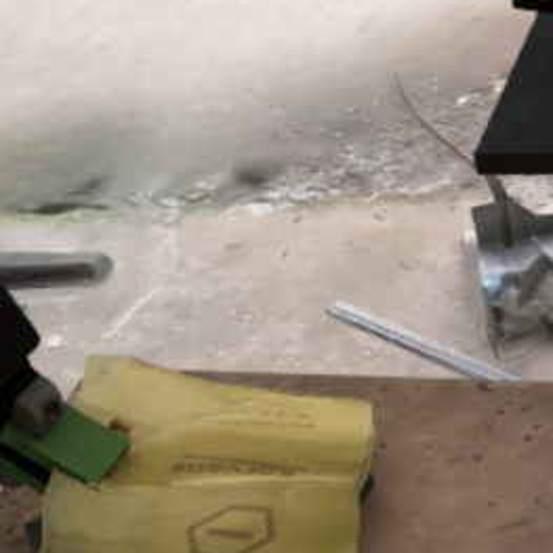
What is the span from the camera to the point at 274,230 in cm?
243.1

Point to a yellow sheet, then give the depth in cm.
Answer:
(217, 514), 55.7 cm

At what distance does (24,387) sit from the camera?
1.880 feet

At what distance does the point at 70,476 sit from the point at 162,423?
0.147 feet

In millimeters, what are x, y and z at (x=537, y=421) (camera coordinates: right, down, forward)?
(101, 56, 624)

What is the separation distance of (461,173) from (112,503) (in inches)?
77.05

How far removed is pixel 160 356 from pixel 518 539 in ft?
5.376

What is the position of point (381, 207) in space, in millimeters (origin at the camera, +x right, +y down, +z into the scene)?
(157, -104, 2433)

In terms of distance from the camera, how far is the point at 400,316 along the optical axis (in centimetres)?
216.6

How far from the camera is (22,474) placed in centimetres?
58.3

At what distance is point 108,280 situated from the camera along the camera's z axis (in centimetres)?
239.1

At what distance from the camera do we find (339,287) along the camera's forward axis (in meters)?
2.258

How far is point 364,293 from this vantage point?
2232 mm

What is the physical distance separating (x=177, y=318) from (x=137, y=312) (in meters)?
0.067

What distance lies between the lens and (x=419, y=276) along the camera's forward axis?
2.243 metres
